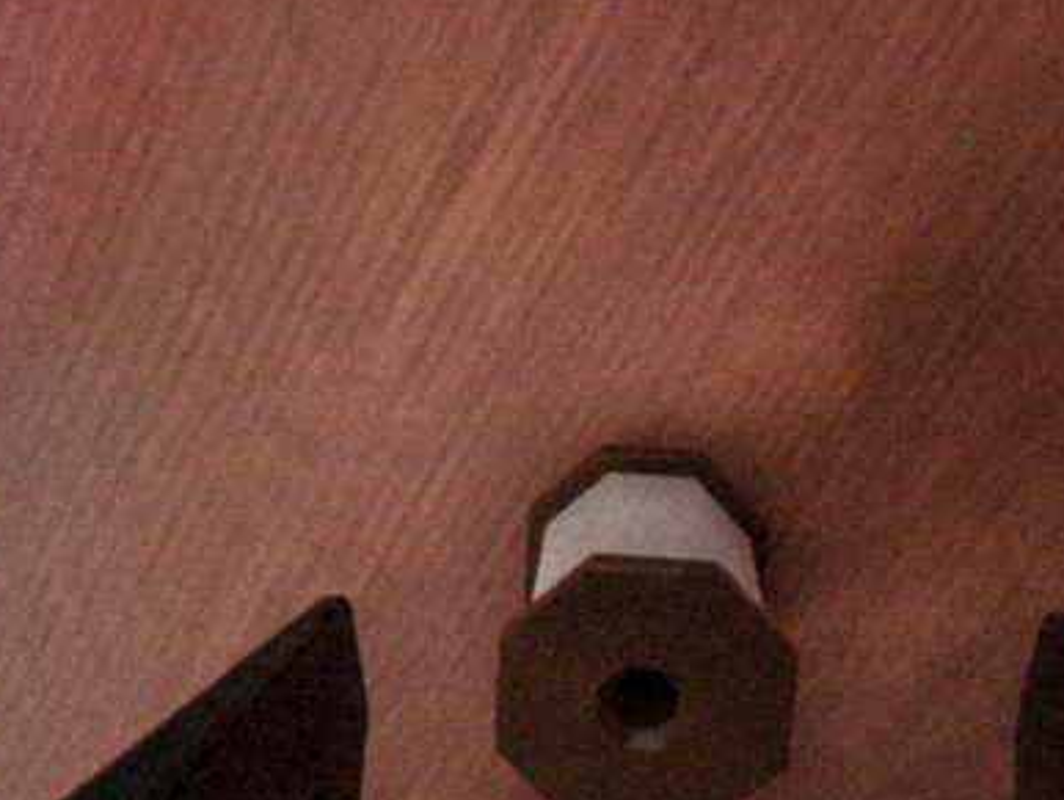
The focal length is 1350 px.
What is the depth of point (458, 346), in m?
0.137
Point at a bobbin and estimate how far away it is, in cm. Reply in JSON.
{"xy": [599, 668], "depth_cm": 11.2}
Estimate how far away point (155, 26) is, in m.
0.128
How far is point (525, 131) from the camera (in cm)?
13.0
